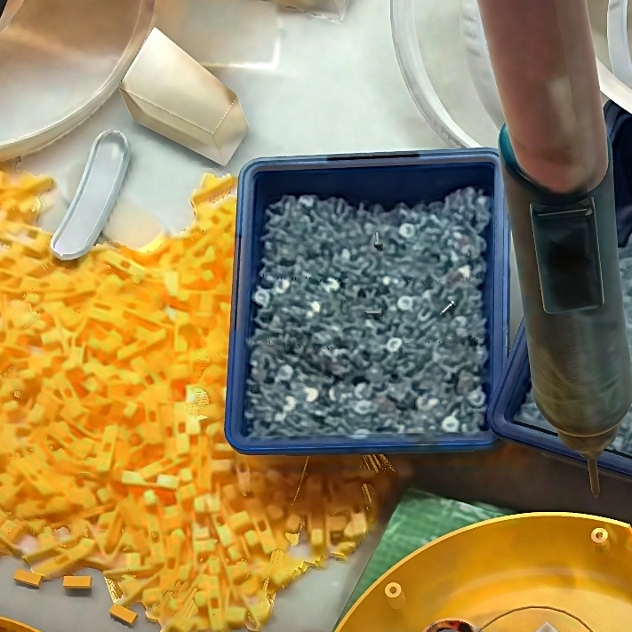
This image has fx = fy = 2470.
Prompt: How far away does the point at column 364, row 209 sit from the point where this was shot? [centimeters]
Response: Roughly 111.0 centimeters

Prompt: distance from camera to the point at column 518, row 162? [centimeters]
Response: Roughly 72.3 centimeters

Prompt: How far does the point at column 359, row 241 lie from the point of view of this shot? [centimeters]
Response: Roughly 110.3 centimeters

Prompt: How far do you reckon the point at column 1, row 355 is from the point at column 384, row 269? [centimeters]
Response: Roughly 18.7 centimeters

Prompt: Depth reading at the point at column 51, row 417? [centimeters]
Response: Roughly 112.1 centimeters

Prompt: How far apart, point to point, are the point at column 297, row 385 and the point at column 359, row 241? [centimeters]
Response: Roughly 7.5 centimeters

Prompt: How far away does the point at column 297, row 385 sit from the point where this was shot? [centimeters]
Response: Roughly 107.5 centimeters

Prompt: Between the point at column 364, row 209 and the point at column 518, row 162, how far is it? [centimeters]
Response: Roughly 38.8 centimeters

